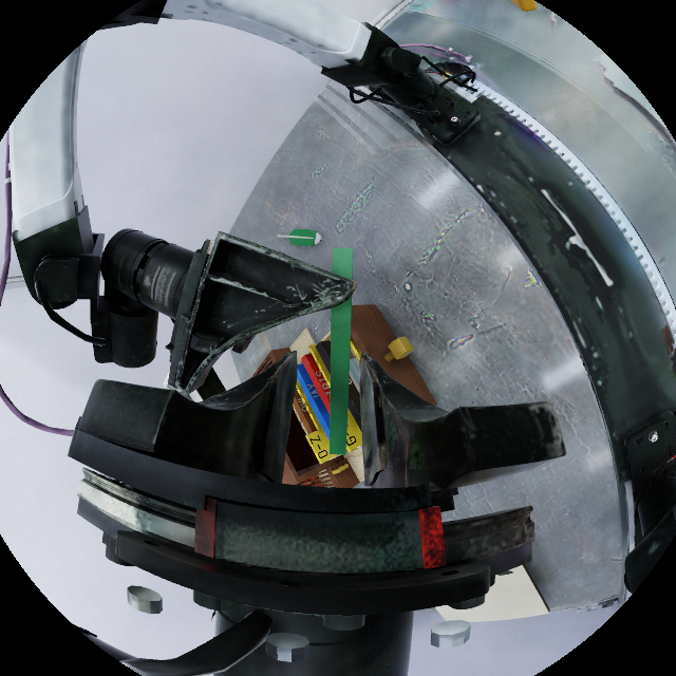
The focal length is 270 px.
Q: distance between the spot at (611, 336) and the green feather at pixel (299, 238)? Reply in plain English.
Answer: Around 50.3 cm, point to point.
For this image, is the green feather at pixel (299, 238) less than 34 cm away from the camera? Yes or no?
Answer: No
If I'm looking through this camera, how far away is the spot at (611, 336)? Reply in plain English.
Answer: Maybe 17.7 cm.
